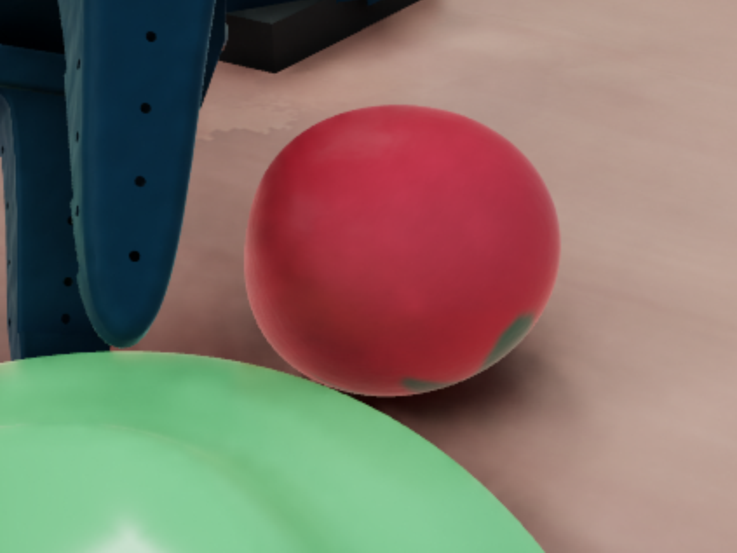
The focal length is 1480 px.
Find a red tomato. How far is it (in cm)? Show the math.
Location: (405, 196)
Edges: (243, 250), (560, 250)
Size in the image = 560 - 243 = 317 px
Actual size ~ 4.9 cm
Distance = focal length * actual size / size in the image = 1480 * 4.9 / 317 = 22.9 cm
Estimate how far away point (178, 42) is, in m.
0.200
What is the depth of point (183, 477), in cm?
17.7
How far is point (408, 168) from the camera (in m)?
0.219
